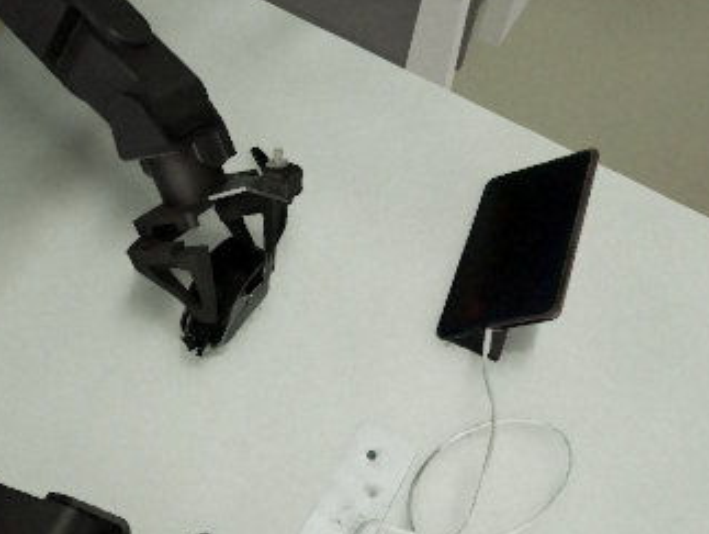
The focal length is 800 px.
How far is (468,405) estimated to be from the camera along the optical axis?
779 millimetres

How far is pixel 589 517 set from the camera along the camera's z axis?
72.7 cm

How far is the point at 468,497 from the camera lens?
2.392 feet

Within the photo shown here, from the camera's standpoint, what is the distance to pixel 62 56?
0.69 meters

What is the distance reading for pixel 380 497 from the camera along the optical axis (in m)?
0.72

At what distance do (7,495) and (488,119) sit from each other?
0.68 m

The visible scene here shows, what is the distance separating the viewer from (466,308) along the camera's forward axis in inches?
31.44

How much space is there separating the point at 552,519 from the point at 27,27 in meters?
0.61

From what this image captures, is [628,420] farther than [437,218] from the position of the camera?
No

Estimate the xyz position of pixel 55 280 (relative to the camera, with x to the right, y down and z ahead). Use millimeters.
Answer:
(-272, 12, 813)

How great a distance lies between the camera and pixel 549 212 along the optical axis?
80.7 cm

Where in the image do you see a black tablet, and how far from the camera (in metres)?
(494,295), 0.781 metres

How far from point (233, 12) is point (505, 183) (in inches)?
16.51

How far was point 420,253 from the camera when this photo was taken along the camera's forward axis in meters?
0.87

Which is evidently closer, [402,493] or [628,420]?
[402,493]

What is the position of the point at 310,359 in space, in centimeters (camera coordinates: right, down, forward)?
(-3.7, 8.9, 79.1)

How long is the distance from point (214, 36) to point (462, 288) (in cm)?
45.6
